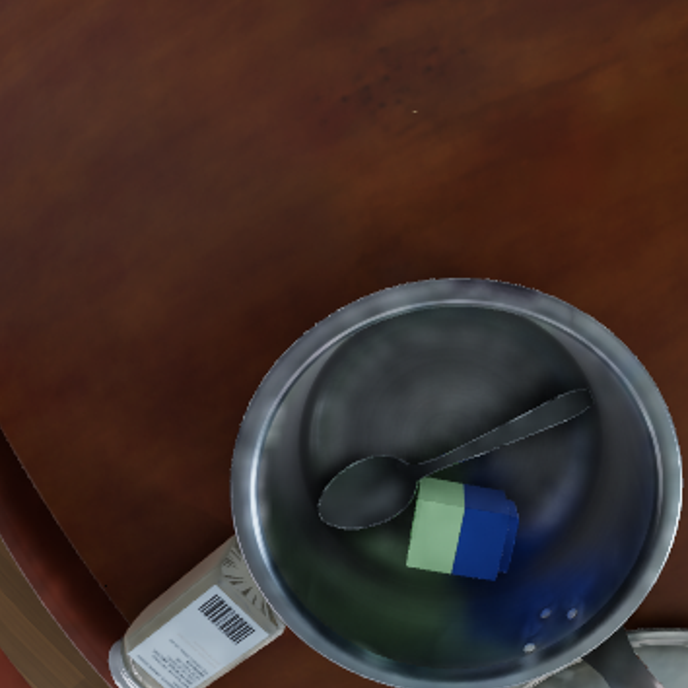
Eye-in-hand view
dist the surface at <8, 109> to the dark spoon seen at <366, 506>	26.5 centimeters.
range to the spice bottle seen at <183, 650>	27.5 centimeters.
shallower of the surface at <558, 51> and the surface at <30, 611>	The surface at <558, 51>.
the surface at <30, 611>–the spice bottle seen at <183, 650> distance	124.6 centimeters.
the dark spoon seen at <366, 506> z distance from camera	28.5 centimeters.
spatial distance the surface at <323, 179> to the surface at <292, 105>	3.6 centimeters.
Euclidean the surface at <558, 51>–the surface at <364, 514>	22.4 centimeters.
